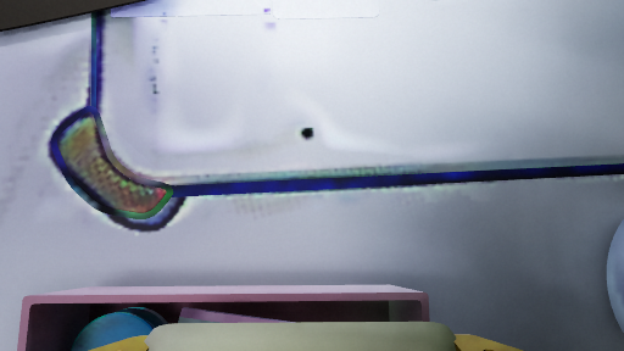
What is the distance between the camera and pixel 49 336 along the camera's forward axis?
112mm

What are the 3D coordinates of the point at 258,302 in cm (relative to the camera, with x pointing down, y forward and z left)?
(3.9, 14.0, 1.6)

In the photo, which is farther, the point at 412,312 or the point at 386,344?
the point at 412,312

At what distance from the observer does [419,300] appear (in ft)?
0.36

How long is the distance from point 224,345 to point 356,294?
1.51 inches

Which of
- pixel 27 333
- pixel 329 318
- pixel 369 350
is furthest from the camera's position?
pixel 329 318

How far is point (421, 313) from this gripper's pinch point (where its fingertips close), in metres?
0.03

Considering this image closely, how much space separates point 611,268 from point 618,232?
13mm

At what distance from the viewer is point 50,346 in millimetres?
113

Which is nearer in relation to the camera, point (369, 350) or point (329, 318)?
point (369, 350)

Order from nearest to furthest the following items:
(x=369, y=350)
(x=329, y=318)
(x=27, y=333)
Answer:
(x=369, y=350)
(x=27, y=333)
(x=329, y=318)

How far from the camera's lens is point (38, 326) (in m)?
0.11

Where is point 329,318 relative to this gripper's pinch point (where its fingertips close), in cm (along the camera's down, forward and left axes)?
(0.8, 5.0, -0.7)

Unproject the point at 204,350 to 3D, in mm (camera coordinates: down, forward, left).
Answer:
(31, 80, 19)

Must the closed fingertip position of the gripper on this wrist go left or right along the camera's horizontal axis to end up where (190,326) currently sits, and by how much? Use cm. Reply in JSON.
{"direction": "left", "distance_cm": 2.0}

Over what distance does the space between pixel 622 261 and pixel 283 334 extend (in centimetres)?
12.0

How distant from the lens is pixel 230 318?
0.13m

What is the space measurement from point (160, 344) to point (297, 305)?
6.4cm

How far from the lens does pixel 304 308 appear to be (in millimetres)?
140

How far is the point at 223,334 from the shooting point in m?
0.08

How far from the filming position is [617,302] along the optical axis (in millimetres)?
145

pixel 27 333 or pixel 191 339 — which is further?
pixel 27 333

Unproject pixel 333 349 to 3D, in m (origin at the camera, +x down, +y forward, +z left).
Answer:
(0.030, 0.080, -0.004)

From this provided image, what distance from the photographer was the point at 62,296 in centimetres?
10.4
